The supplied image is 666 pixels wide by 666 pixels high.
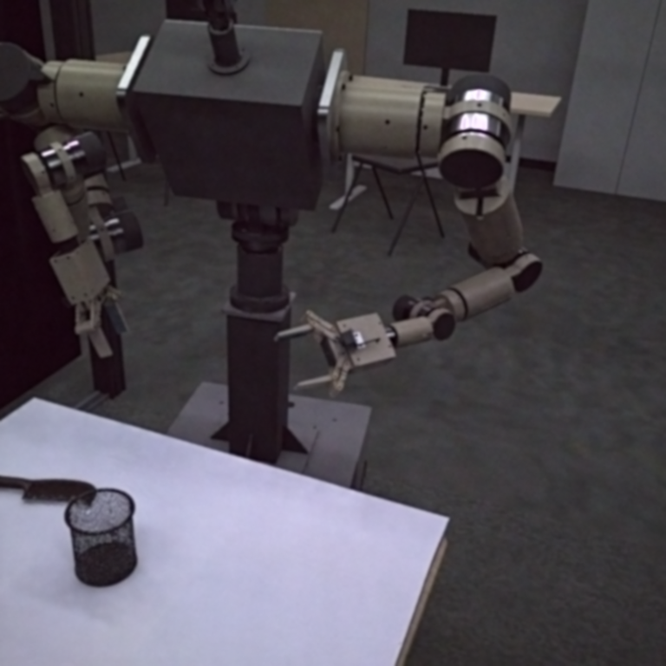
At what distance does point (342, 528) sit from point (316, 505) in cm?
6.4

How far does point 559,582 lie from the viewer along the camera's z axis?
1.860m

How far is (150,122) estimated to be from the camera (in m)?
1.240

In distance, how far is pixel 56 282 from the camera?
2434mm

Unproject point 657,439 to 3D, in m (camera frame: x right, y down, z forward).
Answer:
(1.113, 0.364, 2.468)

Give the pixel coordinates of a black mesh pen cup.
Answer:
[102,574]

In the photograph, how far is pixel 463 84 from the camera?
3.998ft

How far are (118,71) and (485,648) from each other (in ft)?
4.765

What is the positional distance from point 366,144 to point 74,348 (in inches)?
67.78

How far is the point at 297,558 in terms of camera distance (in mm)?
1026

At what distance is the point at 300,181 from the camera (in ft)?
4.269

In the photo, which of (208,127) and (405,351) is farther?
(405,351)

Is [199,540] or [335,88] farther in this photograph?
[335,88]

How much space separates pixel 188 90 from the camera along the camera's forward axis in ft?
3.846

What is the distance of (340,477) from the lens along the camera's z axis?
67.53 inches

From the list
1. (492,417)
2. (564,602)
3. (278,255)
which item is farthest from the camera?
(492,417)

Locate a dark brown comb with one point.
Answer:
(49, 488)

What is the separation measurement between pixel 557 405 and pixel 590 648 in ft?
3.549

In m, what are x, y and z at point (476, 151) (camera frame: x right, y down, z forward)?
(0.230, -0.291, 1.152)
